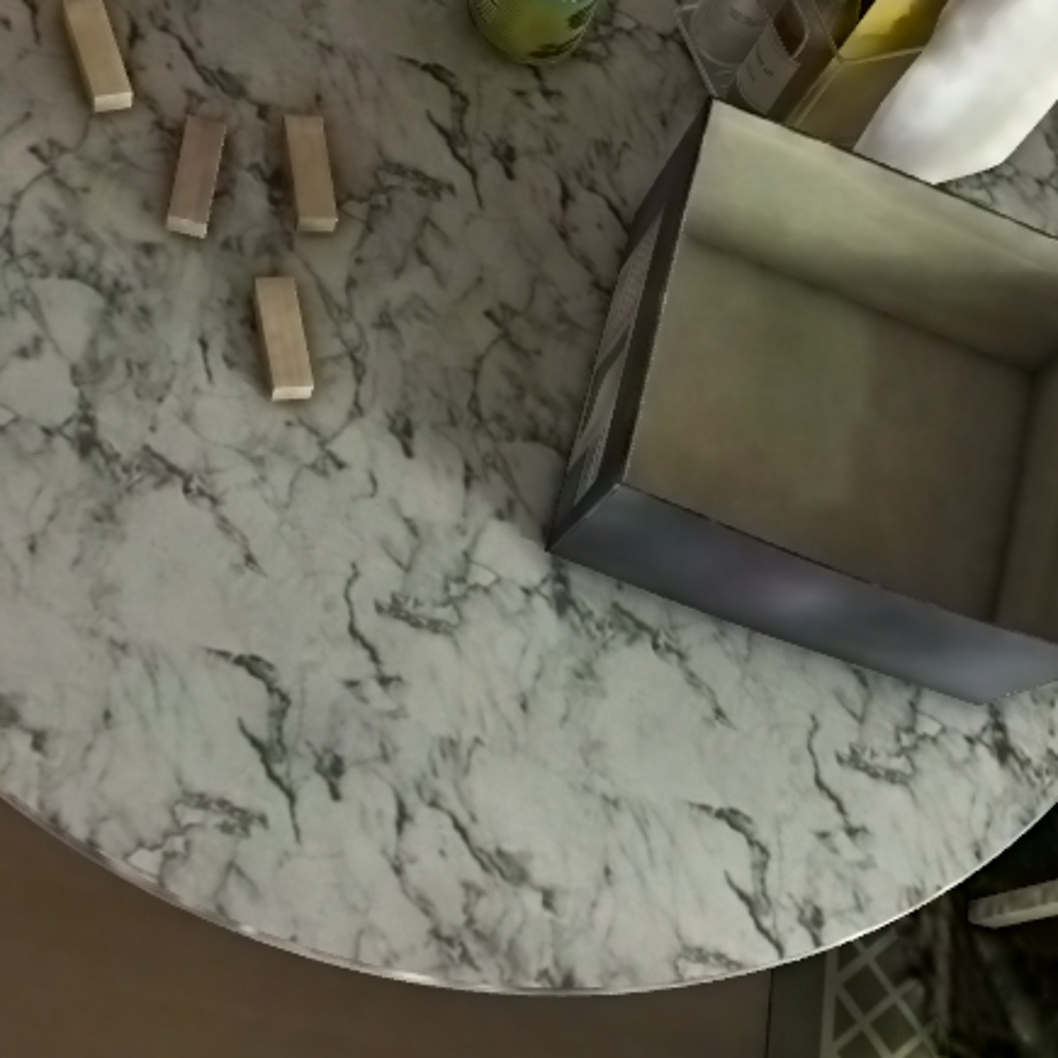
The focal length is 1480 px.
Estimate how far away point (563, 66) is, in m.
1.016
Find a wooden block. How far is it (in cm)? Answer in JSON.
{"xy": [103, 71], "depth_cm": 91.7}
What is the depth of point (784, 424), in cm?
96.6
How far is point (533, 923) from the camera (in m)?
0.836
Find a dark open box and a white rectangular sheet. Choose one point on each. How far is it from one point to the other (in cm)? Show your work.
Dark open box: pixel (837, 351), depth ≈ 99.2 cm
White rectangular sheet: pixel (981, 66), depth ≈ 92.3 cm
Gap across the image ≈ 17.6 cm
Depth gap = 99.2 - 92.3 = 6.9 cm
Straight-line distance = √(gap across the image² + depth gap²) = √(17.6² + 6.9²) = 18.9 cm
